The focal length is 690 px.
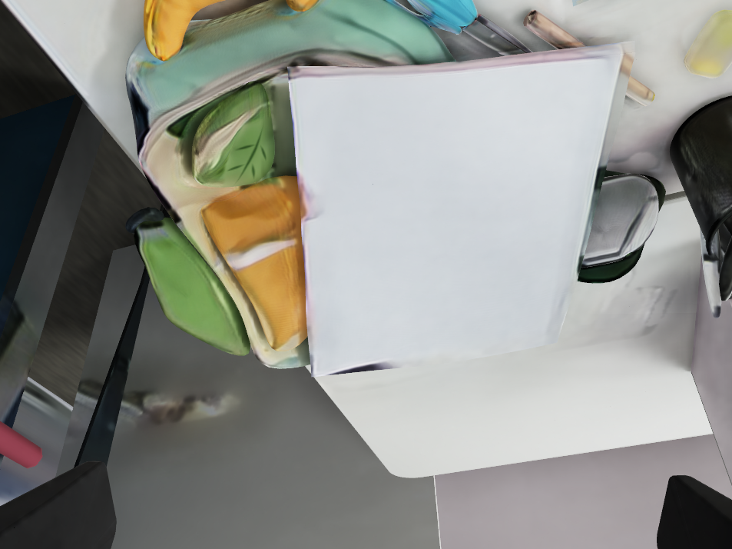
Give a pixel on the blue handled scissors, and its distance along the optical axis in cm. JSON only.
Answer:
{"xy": [429, 1], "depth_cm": 41.7}

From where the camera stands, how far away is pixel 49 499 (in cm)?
9.4

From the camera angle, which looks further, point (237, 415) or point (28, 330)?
point (237, 415)

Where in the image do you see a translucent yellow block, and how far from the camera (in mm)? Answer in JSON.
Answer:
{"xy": [723, 24], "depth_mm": 432}

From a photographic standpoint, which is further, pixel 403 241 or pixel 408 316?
pixel 408 316

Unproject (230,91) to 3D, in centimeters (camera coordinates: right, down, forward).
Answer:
(-8.4, -11.4, 43.2)

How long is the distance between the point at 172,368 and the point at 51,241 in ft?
1.290

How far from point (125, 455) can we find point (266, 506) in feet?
1.082

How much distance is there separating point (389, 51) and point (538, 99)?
101 millimetres

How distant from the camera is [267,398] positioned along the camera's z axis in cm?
128.2

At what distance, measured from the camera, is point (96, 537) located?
10.8 cm

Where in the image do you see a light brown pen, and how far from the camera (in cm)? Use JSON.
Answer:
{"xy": [549, 28], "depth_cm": 43.2}

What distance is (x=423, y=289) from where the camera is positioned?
0.540 meters

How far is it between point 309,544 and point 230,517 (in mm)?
156

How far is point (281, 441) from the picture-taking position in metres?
1.220

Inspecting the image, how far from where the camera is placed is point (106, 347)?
1496 mm

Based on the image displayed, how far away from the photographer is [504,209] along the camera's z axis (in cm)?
49.4

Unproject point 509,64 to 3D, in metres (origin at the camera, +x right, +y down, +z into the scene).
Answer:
(0.088, -0.128, 0.424)

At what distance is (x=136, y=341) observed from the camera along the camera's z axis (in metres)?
1.477

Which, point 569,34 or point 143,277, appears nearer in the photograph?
point 569,34
